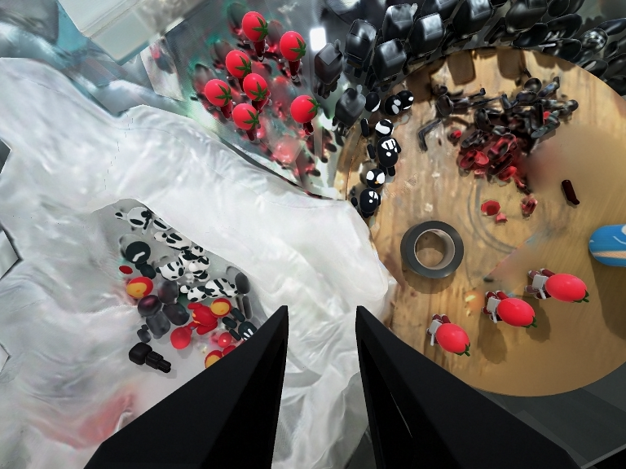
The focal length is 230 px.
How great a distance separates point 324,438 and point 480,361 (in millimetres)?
188

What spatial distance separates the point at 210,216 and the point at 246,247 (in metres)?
0.05

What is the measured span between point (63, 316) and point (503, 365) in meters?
0.47

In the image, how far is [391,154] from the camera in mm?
249

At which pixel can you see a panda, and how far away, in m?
(145, 216), 0.270 m

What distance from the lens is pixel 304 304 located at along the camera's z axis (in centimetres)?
24.6

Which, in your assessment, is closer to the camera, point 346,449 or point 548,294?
point 548,294

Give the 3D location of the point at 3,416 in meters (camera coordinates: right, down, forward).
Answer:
(-0.313, 0.184, 0.236)

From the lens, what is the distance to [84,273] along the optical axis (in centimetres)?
24.3

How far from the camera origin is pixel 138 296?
257 millimetres

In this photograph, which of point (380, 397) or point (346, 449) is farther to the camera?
point (346, 449)

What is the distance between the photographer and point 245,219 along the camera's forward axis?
9.70 inches

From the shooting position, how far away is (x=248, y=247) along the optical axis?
0.743 ft

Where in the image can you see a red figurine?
(246, 114)

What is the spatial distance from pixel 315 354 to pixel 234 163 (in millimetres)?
236

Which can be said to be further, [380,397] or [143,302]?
[143,302]

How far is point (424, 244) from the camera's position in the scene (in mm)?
264

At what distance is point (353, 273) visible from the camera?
8.71 inches

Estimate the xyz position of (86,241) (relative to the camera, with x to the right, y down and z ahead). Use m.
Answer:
(-0.229, 0.007, 0.236)
